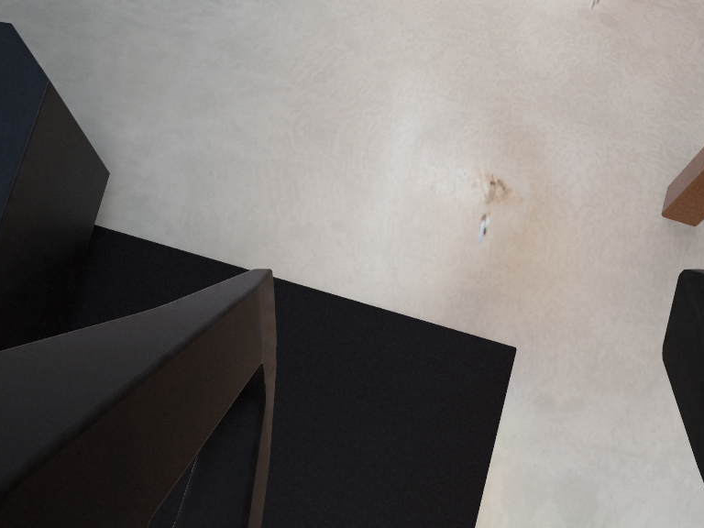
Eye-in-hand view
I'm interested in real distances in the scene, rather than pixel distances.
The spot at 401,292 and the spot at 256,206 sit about 222 millimetres from each other.
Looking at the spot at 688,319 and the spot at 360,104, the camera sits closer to the spot at 688,319.
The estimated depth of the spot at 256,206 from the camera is 1000 millimetres.
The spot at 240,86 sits 1059 millimetres from the camera.
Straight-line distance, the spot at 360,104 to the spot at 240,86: 170 millimetres.
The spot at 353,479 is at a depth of 880 millimetres.
